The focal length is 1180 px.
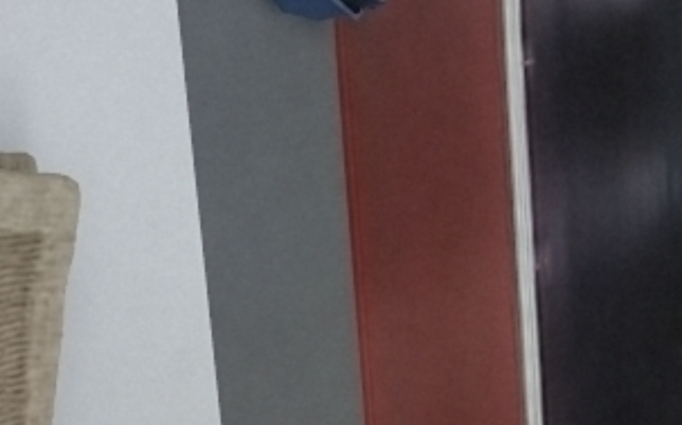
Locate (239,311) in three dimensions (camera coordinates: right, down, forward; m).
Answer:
(-0.157, 0.154, 1.834)

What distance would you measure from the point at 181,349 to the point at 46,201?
0.363 feet

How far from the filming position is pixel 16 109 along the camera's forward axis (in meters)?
0.306

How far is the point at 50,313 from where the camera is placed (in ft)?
0.925

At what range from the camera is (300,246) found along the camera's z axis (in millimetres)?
1994

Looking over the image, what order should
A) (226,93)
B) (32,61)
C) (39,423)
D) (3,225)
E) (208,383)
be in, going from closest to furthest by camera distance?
(3,225), (39,423), (32,61), (208,383), (226,93)

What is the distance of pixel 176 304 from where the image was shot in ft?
1.208

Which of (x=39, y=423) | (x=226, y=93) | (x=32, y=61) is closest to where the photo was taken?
(x=39, y=423)

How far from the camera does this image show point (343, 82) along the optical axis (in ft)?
6.949

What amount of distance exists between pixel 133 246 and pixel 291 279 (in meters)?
1.623

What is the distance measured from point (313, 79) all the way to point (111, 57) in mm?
1699

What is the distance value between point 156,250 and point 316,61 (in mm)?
1697

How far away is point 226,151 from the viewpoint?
5.892 ft

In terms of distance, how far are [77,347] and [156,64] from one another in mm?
90

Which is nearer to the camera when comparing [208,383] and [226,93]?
[208,383]

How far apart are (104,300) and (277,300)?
5.246 ft

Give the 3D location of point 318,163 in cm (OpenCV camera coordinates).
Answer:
(-3.9, -8.6, 204.4)

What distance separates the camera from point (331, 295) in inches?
82.33

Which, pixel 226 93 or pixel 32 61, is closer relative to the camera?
pixel 32 61

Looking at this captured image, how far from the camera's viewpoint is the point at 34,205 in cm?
27.0

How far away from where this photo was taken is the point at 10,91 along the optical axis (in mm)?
304

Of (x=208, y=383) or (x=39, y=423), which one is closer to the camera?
(x=39, y=423)

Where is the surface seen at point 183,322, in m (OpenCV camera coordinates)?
(-0.050, 0.035, 0.372)
